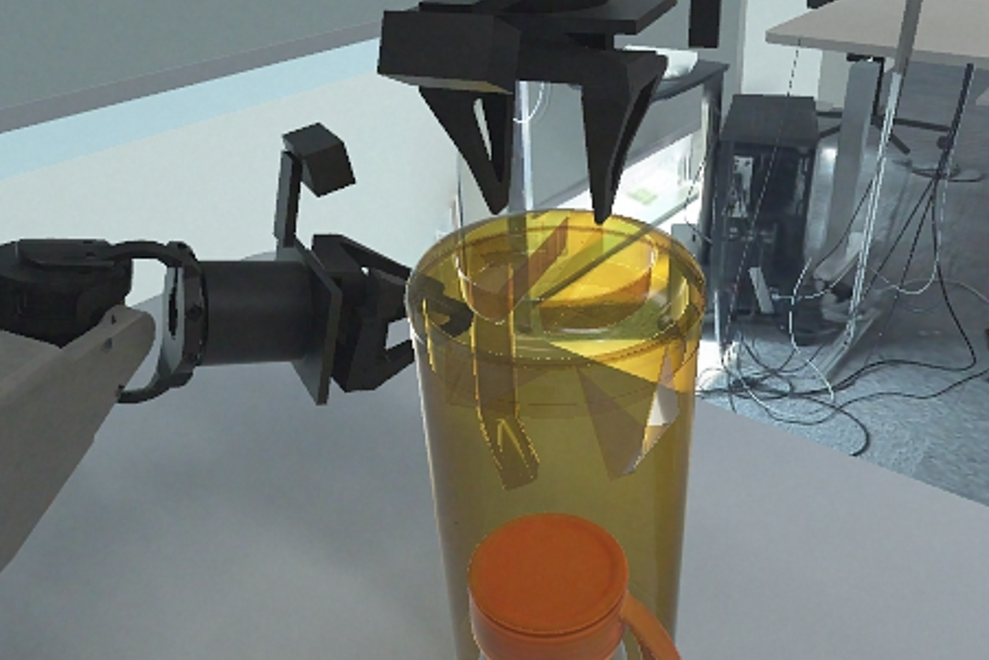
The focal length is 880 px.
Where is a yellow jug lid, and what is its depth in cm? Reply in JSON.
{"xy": [573, 270], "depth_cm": 43.4}
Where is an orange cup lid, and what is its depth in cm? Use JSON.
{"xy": [569, 610], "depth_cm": 35.5}
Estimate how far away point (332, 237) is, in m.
0.529
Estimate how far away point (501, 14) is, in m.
0.358
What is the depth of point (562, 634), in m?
0.346
